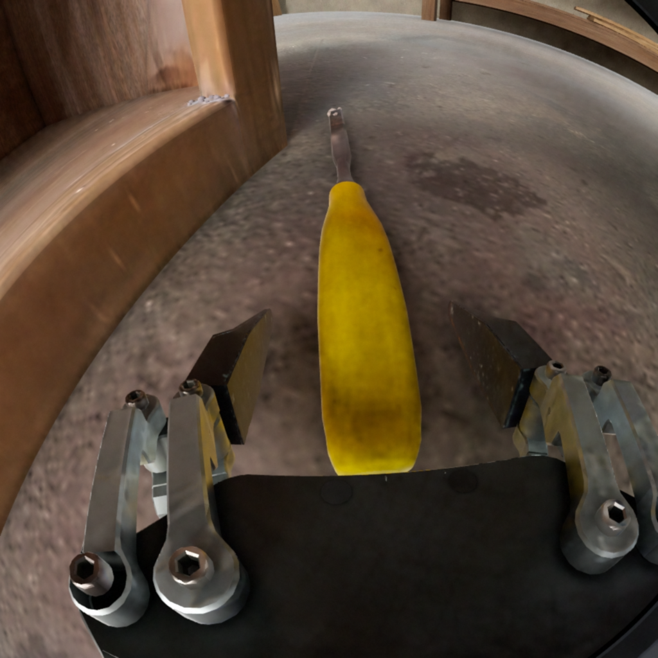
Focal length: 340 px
In this image, the depth of the yellow handled chisel seen at (351, 254) is roughly 124 mm.
The surface at (284, 324) appears at a camera distance of 149 mm.
The estimated depth of the surface at (361, 459) from the camera is 86 mm.
The range from the camera to the surface at (537, 141) is 267 mm.
From the lens, the surface at (31, 452) is about 109 mm away.
